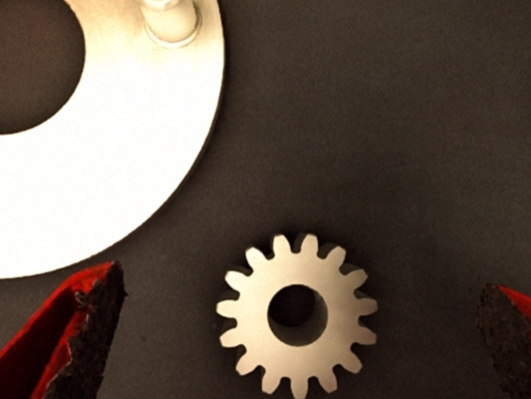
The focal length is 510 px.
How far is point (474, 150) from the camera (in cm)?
16.3
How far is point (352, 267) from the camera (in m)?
0.142
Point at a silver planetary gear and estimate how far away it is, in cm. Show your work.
Pixel: (337, 297)
Opposite edges: (226, 316), (359, 316)
Apparent size = 359 − 226 = 133 px
Physical size ≈ 3.4 cm
Distance = focal length × physical size / apparent size = 510 × 3.4 / 133 = 13.0 cm
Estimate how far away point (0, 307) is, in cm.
15.9
